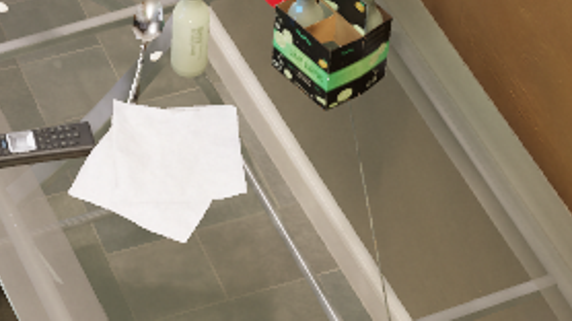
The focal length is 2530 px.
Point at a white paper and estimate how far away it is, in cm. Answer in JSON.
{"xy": [200, 159], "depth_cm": 325.2}
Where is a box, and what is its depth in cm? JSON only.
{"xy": [367, 50], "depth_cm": 330.2}
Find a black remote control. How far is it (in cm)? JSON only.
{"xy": [70, 134], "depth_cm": 324.4}
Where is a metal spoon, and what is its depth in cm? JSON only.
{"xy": [147, 19], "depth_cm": 343.5}
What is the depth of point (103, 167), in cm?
321.5
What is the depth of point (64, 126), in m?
3.254
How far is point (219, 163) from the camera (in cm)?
324.5
